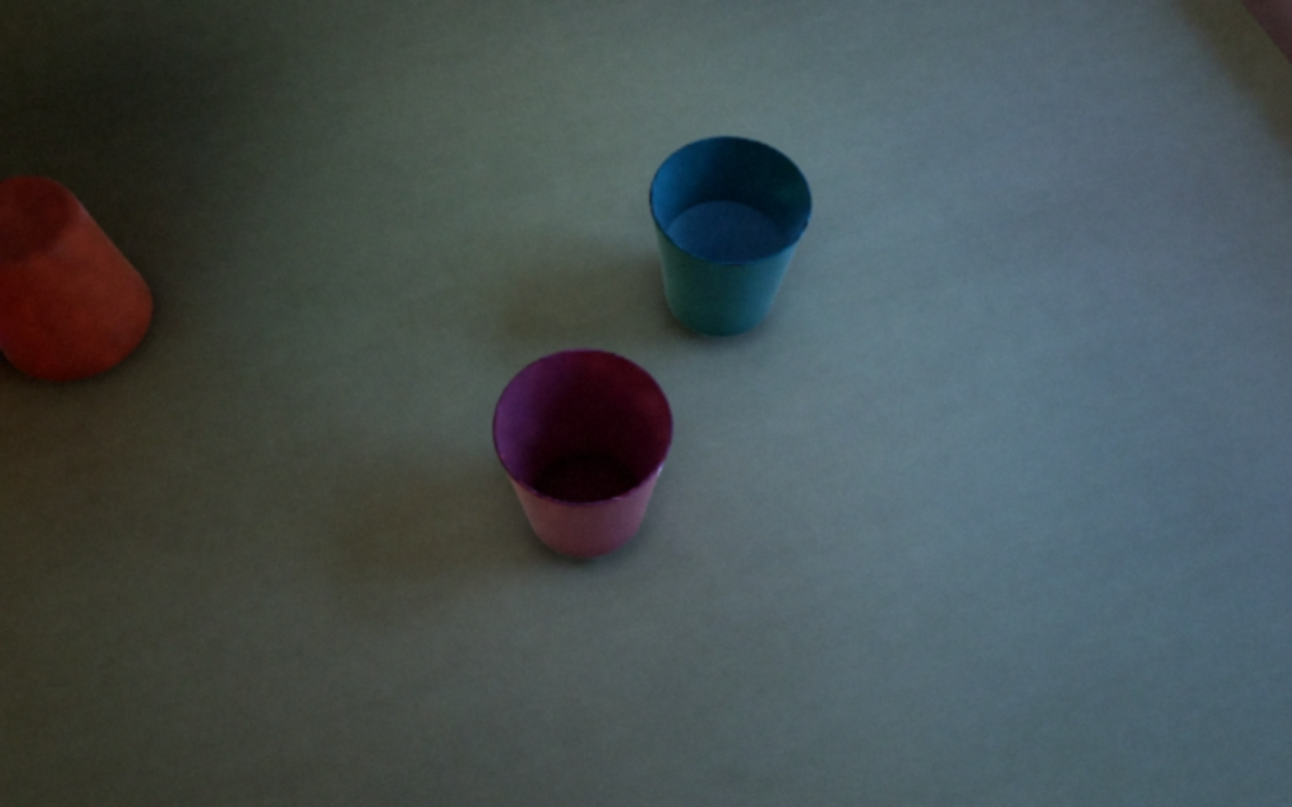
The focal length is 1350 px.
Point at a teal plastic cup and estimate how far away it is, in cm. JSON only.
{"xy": [707, 189], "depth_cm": 67.3}
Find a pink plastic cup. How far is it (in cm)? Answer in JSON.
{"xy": [579, 474], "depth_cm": 64.4}
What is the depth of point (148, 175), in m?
0.731
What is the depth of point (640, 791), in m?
0.574
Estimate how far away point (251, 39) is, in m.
0.782
